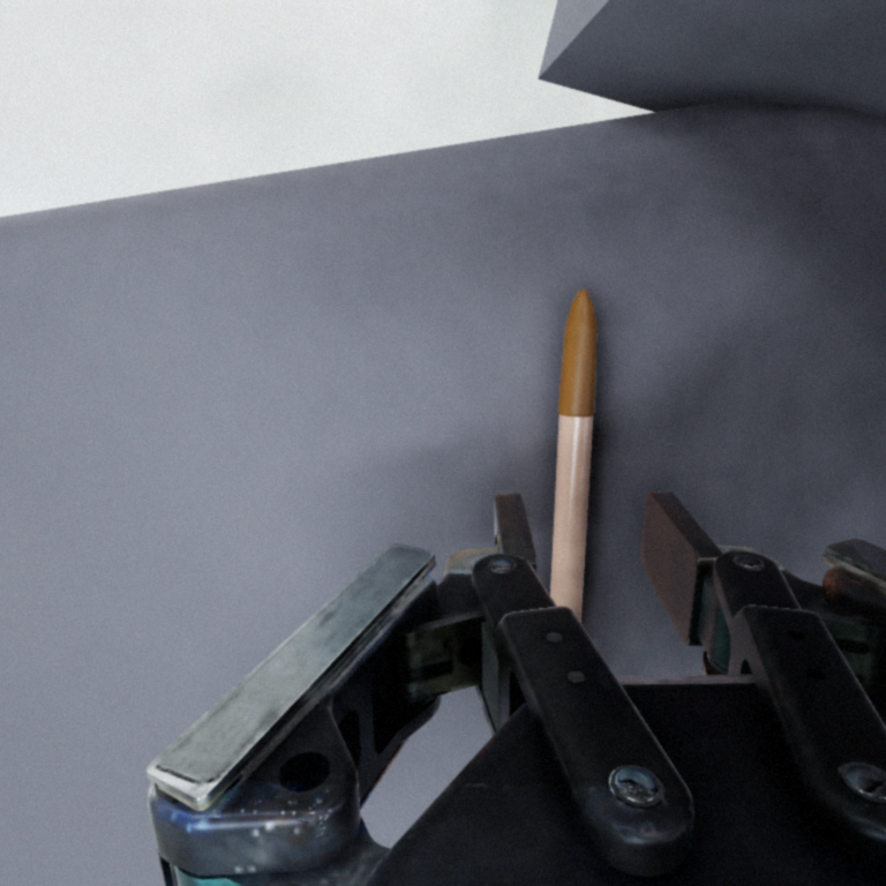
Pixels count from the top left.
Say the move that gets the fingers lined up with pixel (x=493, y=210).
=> 2.3 cm to the left / 8.0 cm up
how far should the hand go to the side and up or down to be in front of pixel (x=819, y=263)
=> 6.8 cm to the right / 6.6 cm up
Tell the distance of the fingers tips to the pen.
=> 1.9 cm
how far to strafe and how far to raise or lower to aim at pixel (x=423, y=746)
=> 4.4 cm to the left / 8.3 cm down
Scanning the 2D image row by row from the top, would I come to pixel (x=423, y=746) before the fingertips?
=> no
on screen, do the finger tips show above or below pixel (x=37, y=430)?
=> below
